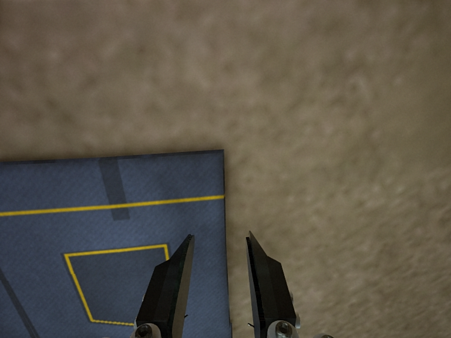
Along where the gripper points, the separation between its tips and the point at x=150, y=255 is 0.7 centimeters.
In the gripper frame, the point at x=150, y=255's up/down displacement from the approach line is 2.5 centimeters down.
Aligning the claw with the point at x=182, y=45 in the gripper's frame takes 1.7 centimeters left and 9.9 centimeters up.
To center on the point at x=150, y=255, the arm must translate left.
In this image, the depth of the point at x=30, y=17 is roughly 10.4 centimeters.
